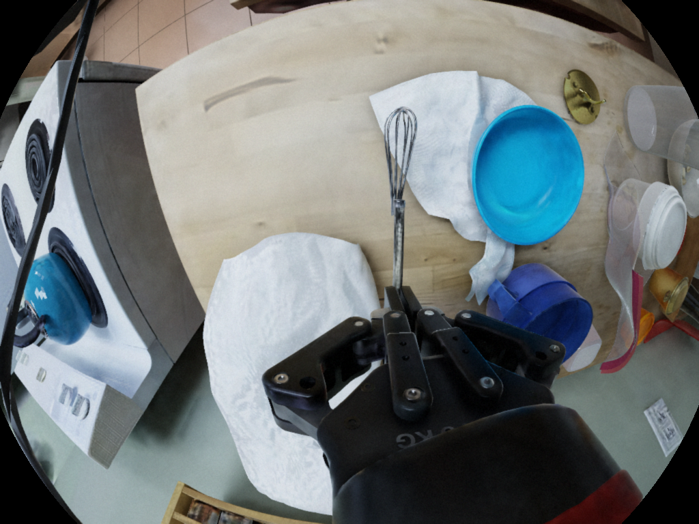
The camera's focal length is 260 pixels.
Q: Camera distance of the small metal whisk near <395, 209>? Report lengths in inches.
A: About 5.9 inches.
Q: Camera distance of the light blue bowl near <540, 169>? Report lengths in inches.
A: About 7.4 inches.
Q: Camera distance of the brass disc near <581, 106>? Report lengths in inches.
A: About 5.9 inches.
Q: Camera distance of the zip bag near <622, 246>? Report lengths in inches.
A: About 6.8 inches.
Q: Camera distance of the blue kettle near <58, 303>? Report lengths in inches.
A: About 9.7 inches.
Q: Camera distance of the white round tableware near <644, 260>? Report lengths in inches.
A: About 5.7 inches.
